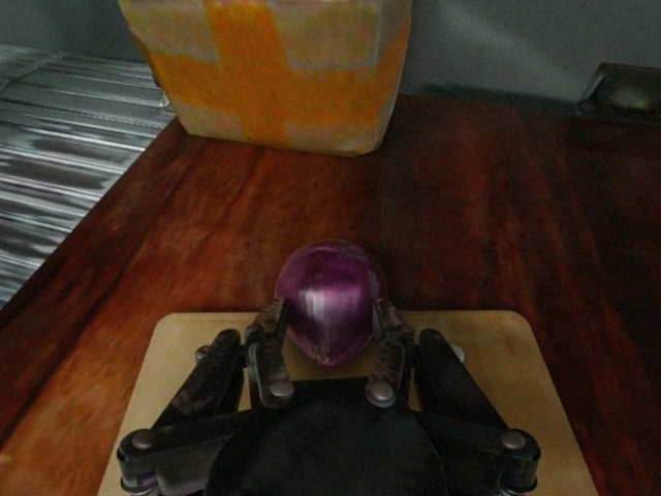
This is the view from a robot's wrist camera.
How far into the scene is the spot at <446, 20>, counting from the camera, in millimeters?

377

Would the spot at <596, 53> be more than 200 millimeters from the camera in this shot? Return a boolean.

true

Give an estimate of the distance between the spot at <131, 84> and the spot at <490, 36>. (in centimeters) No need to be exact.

45

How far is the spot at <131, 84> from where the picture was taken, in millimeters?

441

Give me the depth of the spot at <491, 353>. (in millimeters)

197

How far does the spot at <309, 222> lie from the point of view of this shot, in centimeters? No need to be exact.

29

